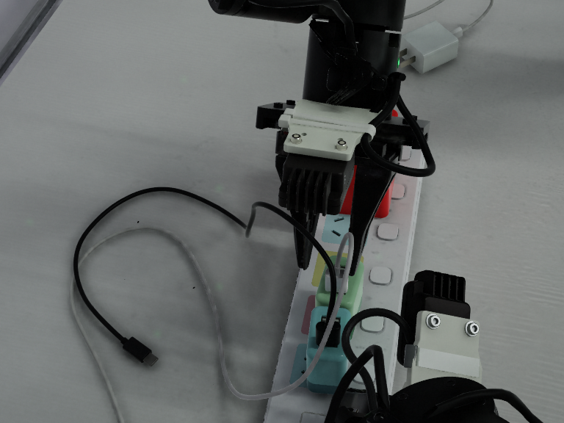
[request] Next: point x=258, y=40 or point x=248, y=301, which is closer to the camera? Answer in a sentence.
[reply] Checking point x=258, y=40 against point x=248, y=301, the one with less depth is point x=248, y=301.
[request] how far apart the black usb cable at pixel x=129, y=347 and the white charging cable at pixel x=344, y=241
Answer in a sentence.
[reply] Measured in 3D, the distance from the black usb cable at pixel x=129, y=347 to the white charging cable at pixel x=344, y=241 is 194 mm.
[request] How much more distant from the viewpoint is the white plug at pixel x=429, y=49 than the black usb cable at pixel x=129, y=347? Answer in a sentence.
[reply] Depth-wise, the white plug at pixel x=429, y=49 exceeds the black usb cable at pixel x=129, y=347 by 179 mm.
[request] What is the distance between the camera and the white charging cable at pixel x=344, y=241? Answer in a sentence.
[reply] Looking through the camera, the white charging cable at pixel x=344, y=241 is about 609 mm away.
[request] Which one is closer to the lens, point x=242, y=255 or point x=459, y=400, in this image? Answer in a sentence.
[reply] Checking point x=242, y=255 against point x=459, y=400, the one with less depth is point x=459, y=400.
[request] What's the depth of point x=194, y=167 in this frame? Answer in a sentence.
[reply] Measured from the camera, point x=194, y=167 is 832 mm away.
